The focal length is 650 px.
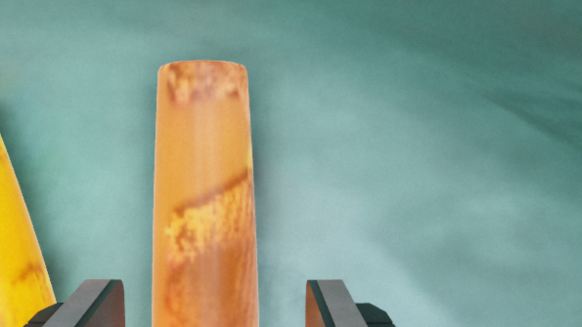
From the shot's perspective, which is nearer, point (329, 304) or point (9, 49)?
point (329, 304)

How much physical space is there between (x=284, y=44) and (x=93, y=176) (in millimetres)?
64

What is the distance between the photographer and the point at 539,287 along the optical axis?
188mm

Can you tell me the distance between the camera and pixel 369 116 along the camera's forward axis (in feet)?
0.599

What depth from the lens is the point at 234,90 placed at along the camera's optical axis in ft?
0.513

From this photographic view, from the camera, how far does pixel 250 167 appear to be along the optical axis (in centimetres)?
16.1

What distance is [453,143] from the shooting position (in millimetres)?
184

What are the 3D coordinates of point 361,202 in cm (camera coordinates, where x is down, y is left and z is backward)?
(1.1, -2.0, -18.3)

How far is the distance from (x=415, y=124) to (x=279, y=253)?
0.052 metres

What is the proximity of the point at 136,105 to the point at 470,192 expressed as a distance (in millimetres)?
97

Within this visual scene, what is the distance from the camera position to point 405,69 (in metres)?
0.176

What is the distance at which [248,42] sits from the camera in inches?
7.00

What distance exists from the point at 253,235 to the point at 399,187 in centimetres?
4.7

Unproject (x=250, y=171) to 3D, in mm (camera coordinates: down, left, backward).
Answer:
(2, 10, -161)

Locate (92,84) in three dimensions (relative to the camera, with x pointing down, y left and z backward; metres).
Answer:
(-0.022, 0.055, -0.177)

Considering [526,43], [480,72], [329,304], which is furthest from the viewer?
[480,72]

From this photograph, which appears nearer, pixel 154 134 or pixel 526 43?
pixel 526 43

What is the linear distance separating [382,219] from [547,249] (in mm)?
48

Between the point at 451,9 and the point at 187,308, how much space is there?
0.091m

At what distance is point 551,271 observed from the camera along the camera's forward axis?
0.188 meters

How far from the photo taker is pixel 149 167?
0.178m

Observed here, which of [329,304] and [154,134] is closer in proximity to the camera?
[329,304]

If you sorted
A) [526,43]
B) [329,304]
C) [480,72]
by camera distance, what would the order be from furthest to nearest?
[480,72] → [526,43] → [329,304]
